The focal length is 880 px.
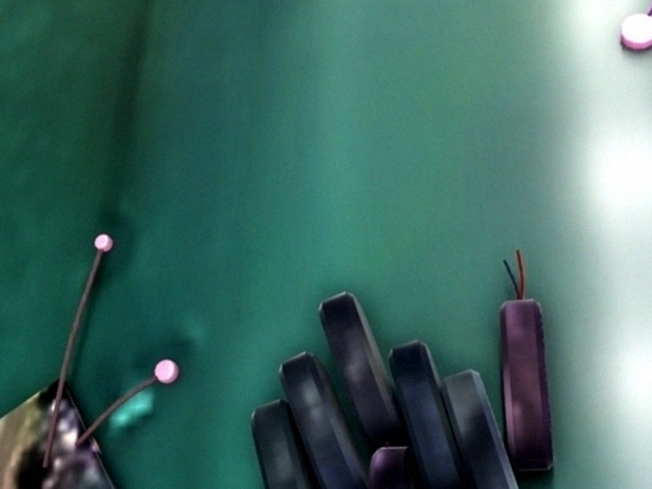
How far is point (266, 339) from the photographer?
0.427ft

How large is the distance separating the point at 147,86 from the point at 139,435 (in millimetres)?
62

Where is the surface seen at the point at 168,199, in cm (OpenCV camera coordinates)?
(-2.6, -0.7, 14.6)

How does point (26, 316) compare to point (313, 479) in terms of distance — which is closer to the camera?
point (313, 479)

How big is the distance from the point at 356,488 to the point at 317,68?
7.2 centimetres

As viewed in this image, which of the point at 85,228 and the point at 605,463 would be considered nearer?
the point at 605,463

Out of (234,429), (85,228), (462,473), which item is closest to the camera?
(462,473)

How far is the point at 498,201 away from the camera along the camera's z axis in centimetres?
13.0

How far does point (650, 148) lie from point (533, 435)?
0.159ft

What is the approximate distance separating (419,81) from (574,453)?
6.3cm

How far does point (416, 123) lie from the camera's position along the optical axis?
13.9 cm

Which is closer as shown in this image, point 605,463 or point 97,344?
point 605,463

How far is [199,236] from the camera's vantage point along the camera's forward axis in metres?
0.141

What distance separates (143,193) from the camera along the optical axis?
0.483ft

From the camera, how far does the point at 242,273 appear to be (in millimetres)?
136

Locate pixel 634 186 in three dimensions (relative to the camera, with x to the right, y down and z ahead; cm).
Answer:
(4.4, -0.8, 12.5)

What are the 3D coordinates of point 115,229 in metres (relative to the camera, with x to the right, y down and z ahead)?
(-0.034, -0.002, 0.146)

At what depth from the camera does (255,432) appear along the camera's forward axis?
11.3 centimetres

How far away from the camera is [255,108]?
14.9cm

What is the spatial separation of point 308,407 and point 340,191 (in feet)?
0.127

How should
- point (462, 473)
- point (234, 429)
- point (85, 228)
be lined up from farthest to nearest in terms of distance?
point (85, 228), point (234, 429), point (462, 473)

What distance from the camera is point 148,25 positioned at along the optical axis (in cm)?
16.3
